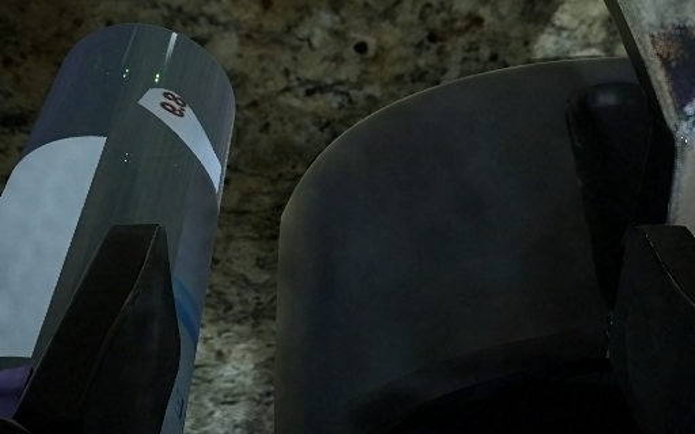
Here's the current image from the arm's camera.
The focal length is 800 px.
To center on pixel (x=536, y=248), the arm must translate right.
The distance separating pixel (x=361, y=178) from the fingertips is 18.1 cm.
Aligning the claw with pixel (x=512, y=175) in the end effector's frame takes 4.6 cm right and 4.9 cm down.
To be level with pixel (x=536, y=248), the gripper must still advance 10.4 cm.
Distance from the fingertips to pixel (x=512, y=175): 15.3 cm.
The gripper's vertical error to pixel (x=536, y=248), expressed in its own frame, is 5.6 cm down.
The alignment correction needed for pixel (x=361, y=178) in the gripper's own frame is 0.1 cm left and 6.4 cm down.
